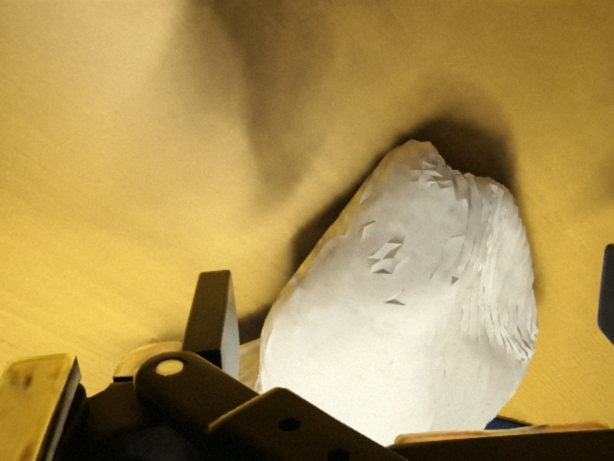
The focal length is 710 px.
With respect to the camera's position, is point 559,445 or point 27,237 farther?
point 27,237

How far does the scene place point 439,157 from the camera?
0.521ft

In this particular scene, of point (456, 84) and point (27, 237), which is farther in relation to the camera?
point (27, 237)

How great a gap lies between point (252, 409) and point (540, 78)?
10.4cm

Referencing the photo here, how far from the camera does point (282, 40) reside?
5.88 inches

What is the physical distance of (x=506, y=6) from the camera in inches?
5.69

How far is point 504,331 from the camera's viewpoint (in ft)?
0.650

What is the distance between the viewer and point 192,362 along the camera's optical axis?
4.55 inches

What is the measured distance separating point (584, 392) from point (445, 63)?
0.167m

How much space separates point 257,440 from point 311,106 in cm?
9.1

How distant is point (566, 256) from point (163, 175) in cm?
11.6

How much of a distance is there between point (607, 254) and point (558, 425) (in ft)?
0.223

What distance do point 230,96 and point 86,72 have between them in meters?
0.031

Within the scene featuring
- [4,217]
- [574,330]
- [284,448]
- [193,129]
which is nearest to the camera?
[284,448]

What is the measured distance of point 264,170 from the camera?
177 mm

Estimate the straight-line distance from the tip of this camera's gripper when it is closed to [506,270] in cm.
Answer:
3.2

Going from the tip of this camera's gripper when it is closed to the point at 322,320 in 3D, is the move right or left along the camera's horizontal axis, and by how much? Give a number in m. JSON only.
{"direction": "left", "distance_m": 0.021}

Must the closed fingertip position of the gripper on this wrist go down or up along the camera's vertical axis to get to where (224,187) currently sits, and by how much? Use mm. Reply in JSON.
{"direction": "up", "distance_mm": 21}

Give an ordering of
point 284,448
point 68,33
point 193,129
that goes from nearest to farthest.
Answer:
point 284,448 < point 68,33 < point 193,129

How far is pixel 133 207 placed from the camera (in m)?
0.186

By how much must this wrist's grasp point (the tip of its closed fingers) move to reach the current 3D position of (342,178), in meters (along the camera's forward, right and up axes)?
(0.006, -0.016, 0.024)

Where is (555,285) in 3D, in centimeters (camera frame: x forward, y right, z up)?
(21.7, 7.6, -1.7)

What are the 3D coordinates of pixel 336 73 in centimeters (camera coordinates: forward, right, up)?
(15.6, 0.6, 3.4)

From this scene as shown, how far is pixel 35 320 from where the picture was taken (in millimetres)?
223

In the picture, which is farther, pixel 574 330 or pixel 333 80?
pixel 574 330

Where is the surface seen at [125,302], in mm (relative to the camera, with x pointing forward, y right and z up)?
(217, -55, -22)

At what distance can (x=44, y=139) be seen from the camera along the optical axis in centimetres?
16.8
